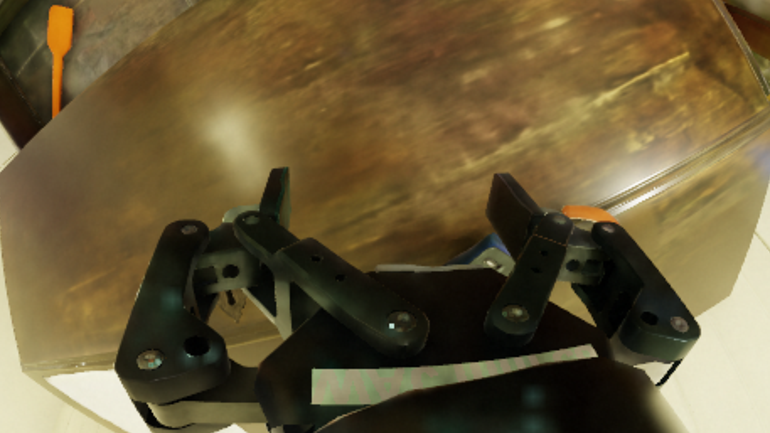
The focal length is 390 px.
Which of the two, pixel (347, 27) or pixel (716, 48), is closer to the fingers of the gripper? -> The closer one is pixel (347, 27).
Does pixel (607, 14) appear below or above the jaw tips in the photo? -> In the photo, pixel (607, 14) is above the jaw tips.
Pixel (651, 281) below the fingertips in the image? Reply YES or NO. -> YES.
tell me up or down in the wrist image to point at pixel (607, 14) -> Head up to aim at pixel (607, 14).
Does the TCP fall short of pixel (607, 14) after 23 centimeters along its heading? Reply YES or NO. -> NO
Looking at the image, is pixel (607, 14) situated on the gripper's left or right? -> Right, that's it.
